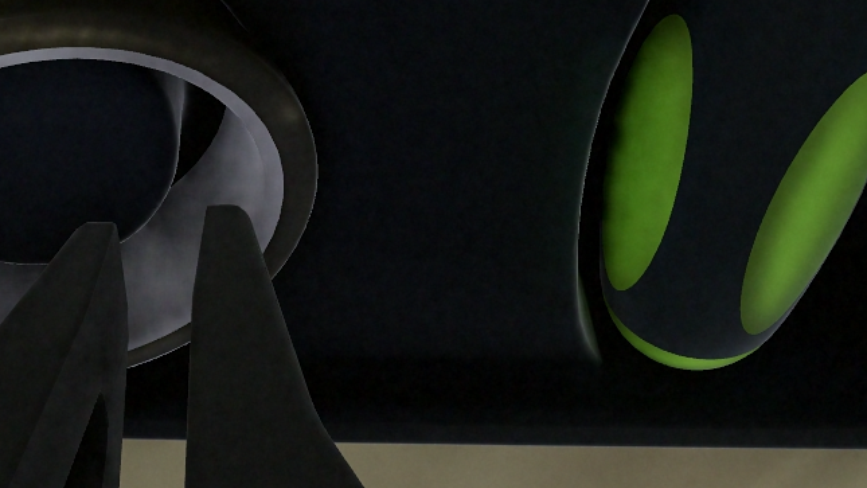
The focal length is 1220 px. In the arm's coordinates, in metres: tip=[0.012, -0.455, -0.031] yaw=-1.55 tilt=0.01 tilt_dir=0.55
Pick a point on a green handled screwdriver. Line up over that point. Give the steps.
Green handled screwdriver: at (807, 86)
Going straight down, the gripper lands at: (184, 105)
Error right in the picture ≈ 0.056 m
Error up in the picture ≈ 0.015 m
Picture right, in the arm's axes = (cos(yaw), sin(yaw)) = (cos(-1.55), sin(-1.55)) = (0.021, -1.000)
Picture up, in the arm's axes = (-sin(yaw), cos(yaw)) = (1.000, 0.021)
Move = error right × picture right + error up × picture up = 0.056 × (0.021, -1.000) + 0.015 × (1.000, 0.021) = (0.016, -0.056) m
New position = tip + move = (0.012, -0.455) + (0.016, -0.056) = (0.028, -0.511) m
Distance to move = √(0.016² + (-0.056)²) = 0.058 m
Already lined up (within 0.02 m)? 0.058 ≥ 0.02, so no
